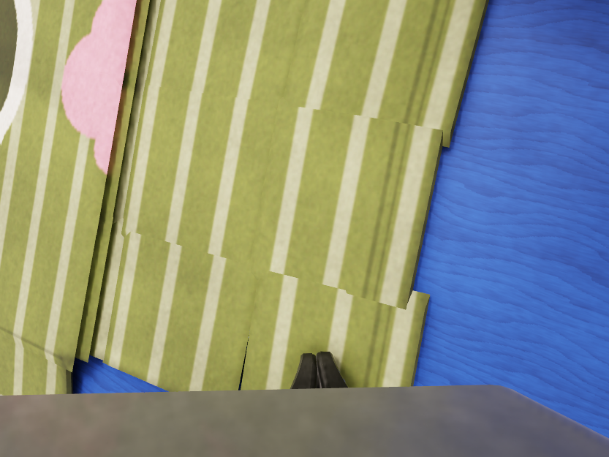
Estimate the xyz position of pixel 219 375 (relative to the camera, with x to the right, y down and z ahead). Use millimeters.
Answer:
(-42, 72, 177)

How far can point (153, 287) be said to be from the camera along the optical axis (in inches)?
7.27

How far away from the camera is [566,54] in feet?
0.42

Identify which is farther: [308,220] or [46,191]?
[46,191]

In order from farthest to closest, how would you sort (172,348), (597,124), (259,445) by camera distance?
(172,348)
(597,124)
(259,445)

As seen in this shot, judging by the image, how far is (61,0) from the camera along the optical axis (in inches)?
7.09

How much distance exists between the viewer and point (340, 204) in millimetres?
153

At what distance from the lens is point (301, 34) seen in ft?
0.50

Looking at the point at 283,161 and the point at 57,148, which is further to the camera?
the point at 57,148

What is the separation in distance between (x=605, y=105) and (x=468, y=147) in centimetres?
4.8

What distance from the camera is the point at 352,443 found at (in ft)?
0.10

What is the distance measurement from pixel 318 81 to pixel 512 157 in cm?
8.6

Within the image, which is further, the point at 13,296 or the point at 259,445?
the point at 13,296

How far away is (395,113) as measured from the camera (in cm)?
14.4

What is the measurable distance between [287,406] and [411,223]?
0.12 m

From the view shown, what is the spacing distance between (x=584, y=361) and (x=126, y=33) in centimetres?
24.8

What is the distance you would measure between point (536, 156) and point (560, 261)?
0.135 ft

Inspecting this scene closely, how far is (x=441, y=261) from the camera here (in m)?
0.15

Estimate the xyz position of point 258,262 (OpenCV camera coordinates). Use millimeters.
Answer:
(-22, 16, 166)

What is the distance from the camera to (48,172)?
0.19 m

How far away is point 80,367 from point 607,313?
0.26 metres

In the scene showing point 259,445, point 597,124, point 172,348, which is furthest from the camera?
point 172,348

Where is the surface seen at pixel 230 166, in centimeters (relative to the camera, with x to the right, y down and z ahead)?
(-3.6, -3.0, 16.7)
